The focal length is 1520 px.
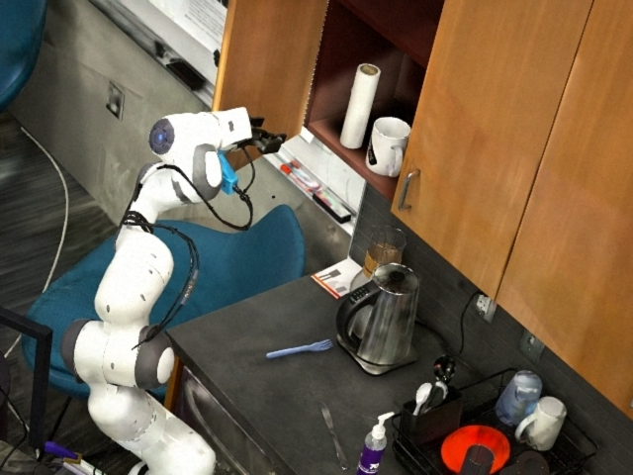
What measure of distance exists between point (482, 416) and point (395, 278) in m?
0.39

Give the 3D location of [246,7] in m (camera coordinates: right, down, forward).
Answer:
(-0.142, -0.467, 3.089)

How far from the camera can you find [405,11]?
3.33 meters

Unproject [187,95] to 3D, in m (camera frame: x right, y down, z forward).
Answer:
(-0.406, -0.446, 4.777)

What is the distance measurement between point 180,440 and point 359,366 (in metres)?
0.81

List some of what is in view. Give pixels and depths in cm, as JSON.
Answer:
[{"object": "white paper roll", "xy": [361, 100], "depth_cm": 343.3}, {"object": "white picture card", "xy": [337, 288], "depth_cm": 393.9}, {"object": "cabinet door", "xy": [498, 123], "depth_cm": 304.0}, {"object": "silver electric kettle", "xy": [388, 339], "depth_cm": 366.9}, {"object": "blue plastic fork", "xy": [298, 349], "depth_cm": 372.7}, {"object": "knife", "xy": [340, 457], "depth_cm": 347.2}]

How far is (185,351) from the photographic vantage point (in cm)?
366.1

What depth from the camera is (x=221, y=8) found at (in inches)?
175.09

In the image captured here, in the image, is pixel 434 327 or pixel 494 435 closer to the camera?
pixel 494 435

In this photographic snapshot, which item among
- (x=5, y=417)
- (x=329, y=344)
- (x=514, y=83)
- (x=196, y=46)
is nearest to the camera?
(x=514, y=83)

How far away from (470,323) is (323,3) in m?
0.91

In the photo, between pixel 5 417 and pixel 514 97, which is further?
pixel 5 417

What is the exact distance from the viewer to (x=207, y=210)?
4882mm

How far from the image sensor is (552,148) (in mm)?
2947

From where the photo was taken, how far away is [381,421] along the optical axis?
329.9 cm

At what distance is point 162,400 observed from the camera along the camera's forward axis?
400.3 cm

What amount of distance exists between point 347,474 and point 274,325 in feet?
1.66

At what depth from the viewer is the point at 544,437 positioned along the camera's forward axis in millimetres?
3521
